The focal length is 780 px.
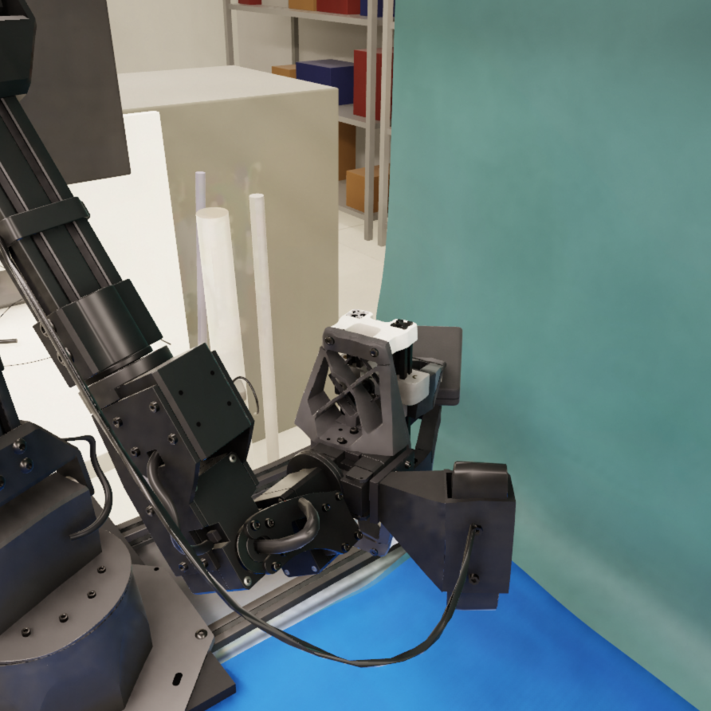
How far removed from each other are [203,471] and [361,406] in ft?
0.364

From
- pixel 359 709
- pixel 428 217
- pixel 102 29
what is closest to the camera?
pixel 359 709

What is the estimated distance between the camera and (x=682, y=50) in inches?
18.59

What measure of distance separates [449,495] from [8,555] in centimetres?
26.2

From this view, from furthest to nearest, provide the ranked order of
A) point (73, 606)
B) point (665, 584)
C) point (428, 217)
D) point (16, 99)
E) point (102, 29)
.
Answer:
point (102, 29) > point (428, 217) > point (665, 584) > point (73, 606) > point (16, 99)

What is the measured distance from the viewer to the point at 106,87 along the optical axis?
3.917 ft

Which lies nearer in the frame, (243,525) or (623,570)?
(243,525)

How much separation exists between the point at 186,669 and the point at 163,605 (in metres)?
0.064

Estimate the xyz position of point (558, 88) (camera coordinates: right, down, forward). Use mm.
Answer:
(144, -189, 552)

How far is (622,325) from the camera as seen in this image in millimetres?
561

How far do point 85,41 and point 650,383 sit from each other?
977 mm

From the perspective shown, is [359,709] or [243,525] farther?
[359,709]

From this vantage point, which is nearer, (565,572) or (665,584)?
(665,584)

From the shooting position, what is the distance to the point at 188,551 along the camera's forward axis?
0.300 meters

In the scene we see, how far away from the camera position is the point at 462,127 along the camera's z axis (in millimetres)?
638

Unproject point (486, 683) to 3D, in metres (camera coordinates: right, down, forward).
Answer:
(0.093, 0.233, 0.555)

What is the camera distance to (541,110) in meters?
0.569

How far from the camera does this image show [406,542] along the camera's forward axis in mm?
412

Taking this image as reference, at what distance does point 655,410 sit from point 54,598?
0.423 meters

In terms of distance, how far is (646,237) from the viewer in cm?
52.7

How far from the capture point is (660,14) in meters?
0.477

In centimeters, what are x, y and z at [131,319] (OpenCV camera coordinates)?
(-10.4, -1.7, 36.6)

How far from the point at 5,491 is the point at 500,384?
0.396m
